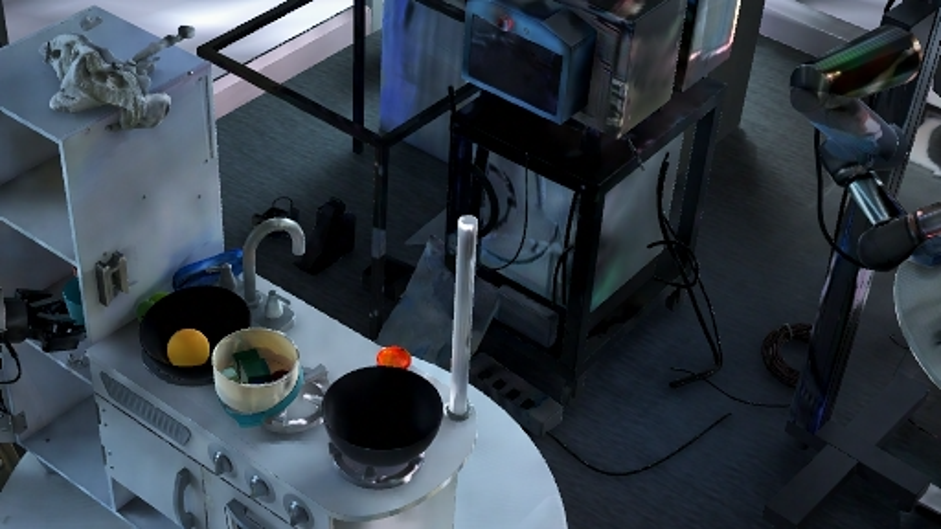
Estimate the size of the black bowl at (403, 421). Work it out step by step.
Real span ≈ 16.9 cm
Opposite edges: (322, 416), (442, 416)
Span in the image = 442 - 322 = 120 px
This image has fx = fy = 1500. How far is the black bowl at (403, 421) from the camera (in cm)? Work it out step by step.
Distance = focal length * real span / span in the image = 1500 * 16.9 / 120 = 211.2 cm
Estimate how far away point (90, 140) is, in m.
2.093
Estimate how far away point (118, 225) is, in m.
2.216
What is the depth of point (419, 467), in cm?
211.7
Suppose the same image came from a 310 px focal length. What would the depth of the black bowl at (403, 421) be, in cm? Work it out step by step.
Distance = focal length * real span / span in the image = 310 * 16.9 / 120 = 43.7 cm
